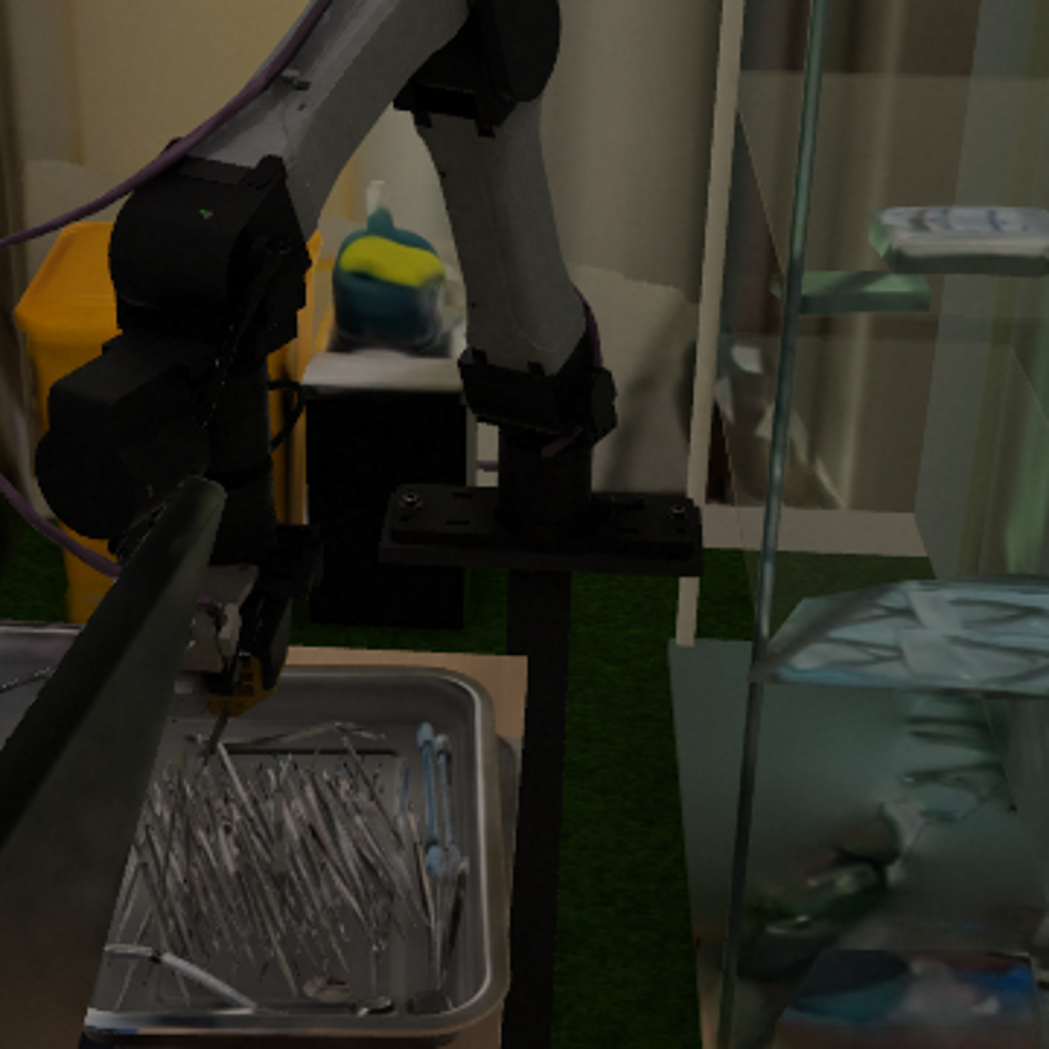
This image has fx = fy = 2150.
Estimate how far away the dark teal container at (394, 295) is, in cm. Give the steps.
True size ≈ 21.0 cm
Edge pixels: (389, 192), (389, 358)
Size in the image = 358 − 192 = 166 px
Depth = focal length × true size / size in the image = 2150 × 21.0 / 166 = 272.0 cm
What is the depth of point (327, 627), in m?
2.825
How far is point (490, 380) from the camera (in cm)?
132.5
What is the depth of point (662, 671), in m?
2.725
